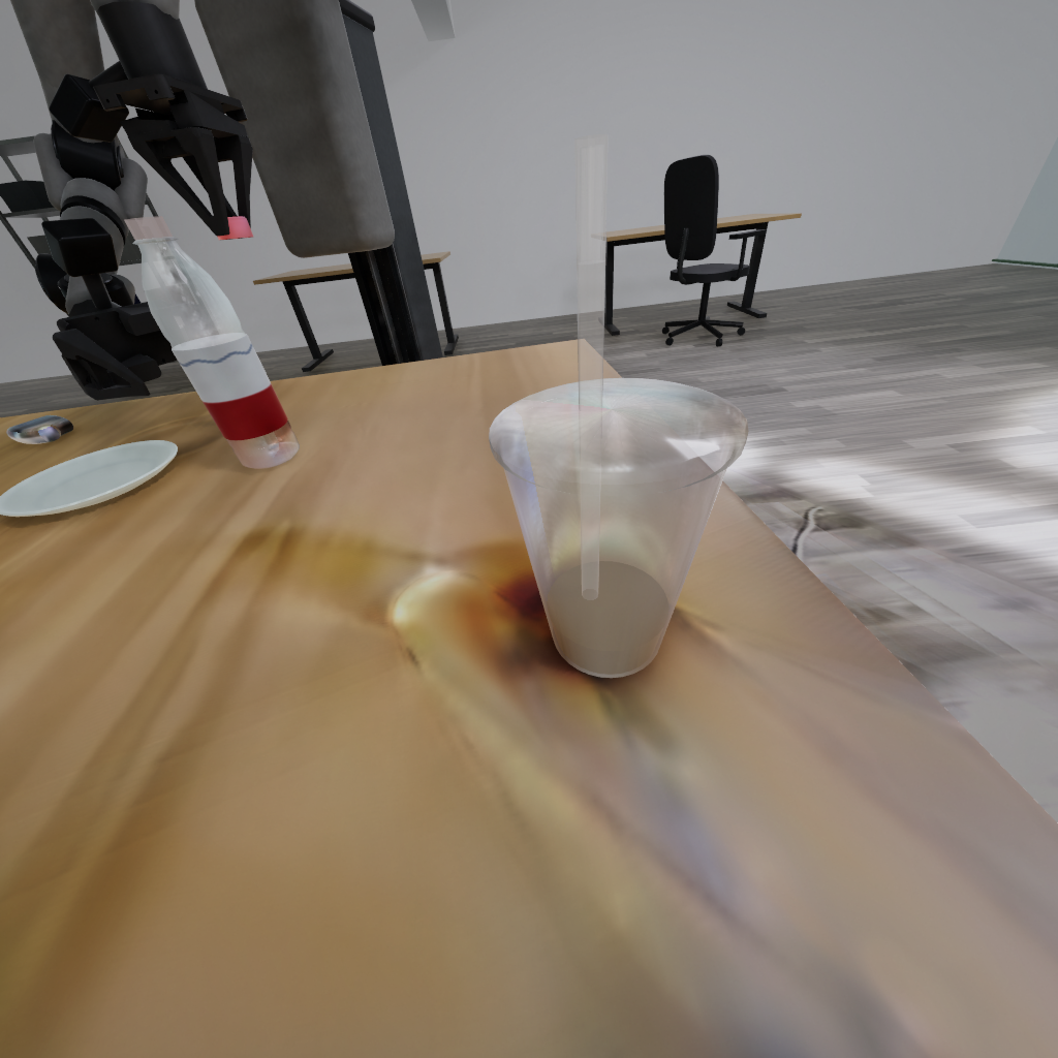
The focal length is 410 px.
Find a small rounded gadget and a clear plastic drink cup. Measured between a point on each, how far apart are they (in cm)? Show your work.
Small rounded gadget: pixel (51, 431), depth ≈ 57.3 cm
Clear plastic drink cup: pixel (600, 477), depth ≈ 12.1 cm
Difference in the image plane ≈ 69.8 cm
Depth difference = 57.3 − 12.1 = 45.2 cm
Total distance = √(difference in the image plane² + depth difference²) = √(69.8² + 45.2²) = 83.2 cm
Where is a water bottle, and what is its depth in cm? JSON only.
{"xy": [263, 438], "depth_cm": 41.5}
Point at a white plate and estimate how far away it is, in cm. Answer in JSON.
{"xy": [25, 499], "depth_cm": 42.0}
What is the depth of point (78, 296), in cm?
44.0
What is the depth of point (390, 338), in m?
0.85
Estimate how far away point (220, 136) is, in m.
0.39
